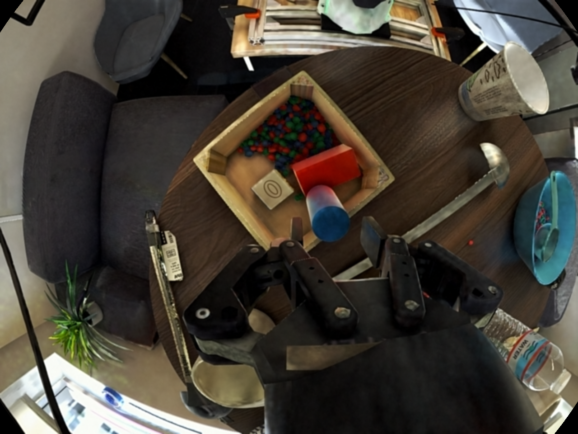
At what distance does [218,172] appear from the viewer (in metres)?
0.231

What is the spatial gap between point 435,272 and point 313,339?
91 mm

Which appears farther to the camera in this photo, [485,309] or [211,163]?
[211,163]

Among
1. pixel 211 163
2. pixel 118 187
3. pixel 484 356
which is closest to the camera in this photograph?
pixel 484 356

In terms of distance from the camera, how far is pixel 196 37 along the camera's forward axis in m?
1.180

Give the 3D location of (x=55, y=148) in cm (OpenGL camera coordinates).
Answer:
(-96.9, 28.4, -60.8)

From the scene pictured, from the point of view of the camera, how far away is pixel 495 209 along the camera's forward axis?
255 millimetres

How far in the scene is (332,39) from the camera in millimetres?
442

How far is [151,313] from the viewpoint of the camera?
0.831m

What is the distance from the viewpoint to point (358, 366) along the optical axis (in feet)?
0.125

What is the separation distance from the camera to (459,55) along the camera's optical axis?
113.8 centimetres

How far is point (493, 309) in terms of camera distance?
0.233 ft

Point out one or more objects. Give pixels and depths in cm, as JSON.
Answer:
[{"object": "pebbles", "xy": [298, 103], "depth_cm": 22.2}, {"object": "blue cylinder block", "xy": [326, 207], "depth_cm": 16.8}, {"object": "long thin strip", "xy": [166, 261], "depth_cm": 26.6}, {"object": "gray chair", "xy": [124, 45], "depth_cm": 86.7}, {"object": "paper cup", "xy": [503, 88], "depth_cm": 15.0}, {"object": "metal ladle", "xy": [498, 165], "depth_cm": 19.9}]

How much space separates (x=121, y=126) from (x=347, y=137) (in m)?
1.170

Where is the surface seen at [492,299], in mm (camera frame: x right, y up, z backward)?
(87, -35, -70)

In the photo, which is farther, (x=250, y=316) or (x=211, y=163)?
(x=250, y=316)

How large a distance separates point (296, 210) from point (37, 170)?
1.111 meters

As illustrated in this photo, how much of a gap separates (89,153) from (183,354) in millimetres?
1067
